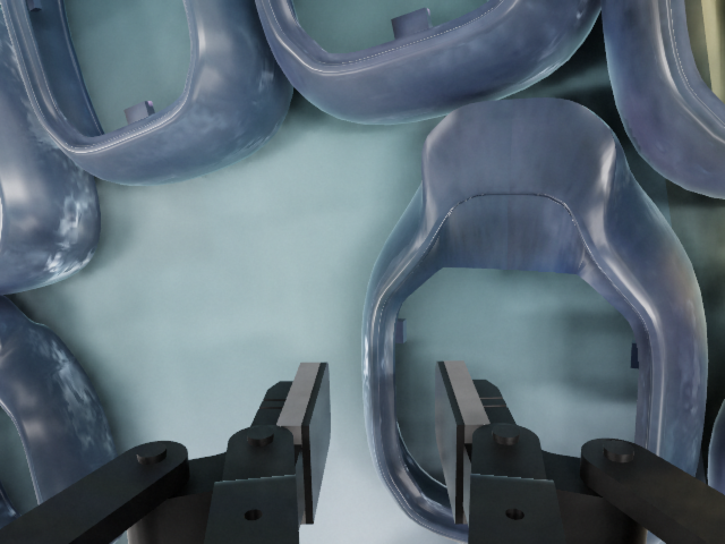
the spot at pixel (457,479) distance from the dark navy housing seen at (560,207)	0.063 meters
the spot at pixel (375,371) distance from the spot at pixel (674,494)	0.080 meters
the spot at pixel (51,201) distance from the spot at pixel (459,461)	0.168 meters
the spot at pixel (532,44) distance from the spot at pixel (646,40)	0.024 meters
